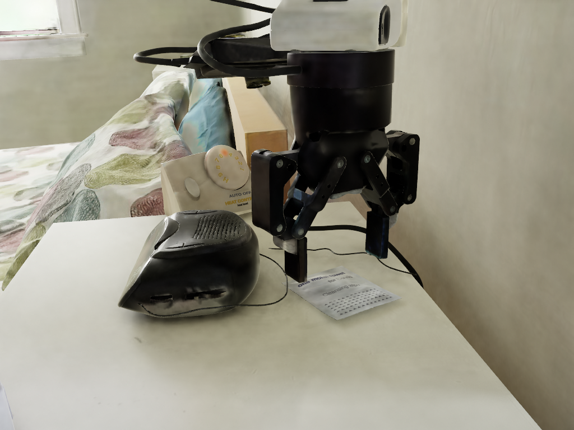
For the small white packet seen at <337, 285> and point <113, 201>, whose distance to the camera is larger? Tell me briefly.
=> That would be point <113, 201>.
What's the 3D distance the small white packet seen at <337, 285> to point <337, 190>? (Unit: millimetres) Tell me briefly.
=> ~91 mm
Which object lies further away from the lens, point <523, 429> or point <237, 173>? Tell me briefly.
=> That would be point <237, 173>.
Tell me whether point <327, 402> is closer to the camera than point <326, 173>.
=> Yep
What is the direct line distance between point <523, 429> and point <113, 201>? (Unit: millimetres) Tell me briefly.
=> Straight line: 653 mm.
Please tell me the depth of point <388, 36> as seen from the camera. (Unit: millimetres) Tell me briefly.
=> Depth: 344 mm.
